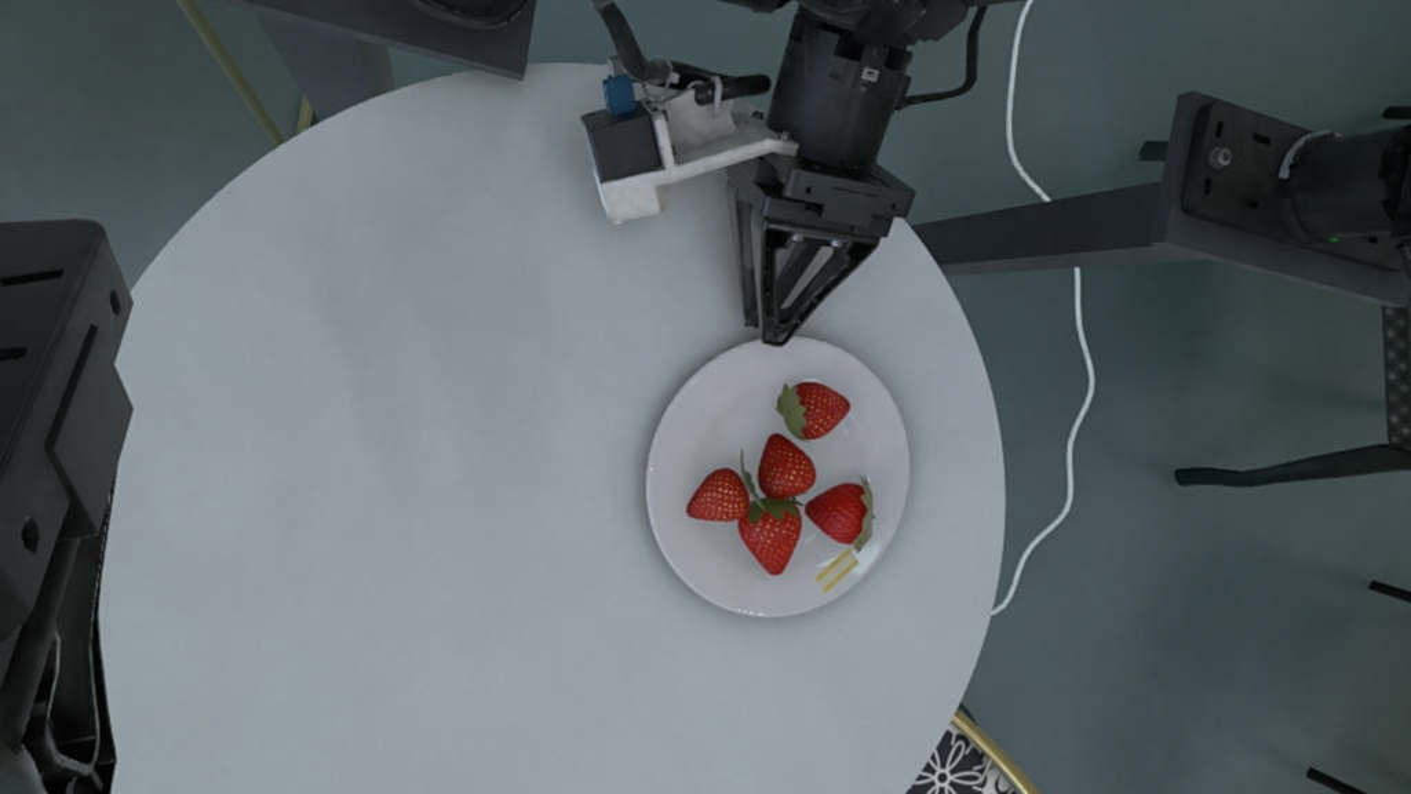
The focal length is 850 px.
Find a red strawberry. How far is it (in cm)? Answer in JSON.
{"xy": [834, 510], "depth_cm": 46.3}
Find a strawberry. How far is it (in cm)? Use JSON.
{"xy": [804, 404], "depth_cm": 45.1}
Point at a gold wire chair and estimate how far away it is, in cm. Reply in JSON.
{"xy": [966, 728], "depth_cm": 72.8}
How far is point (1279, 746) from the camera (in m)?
1.61
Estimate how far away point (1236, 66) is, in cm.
142.4
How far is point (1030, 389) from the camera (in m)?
1.36
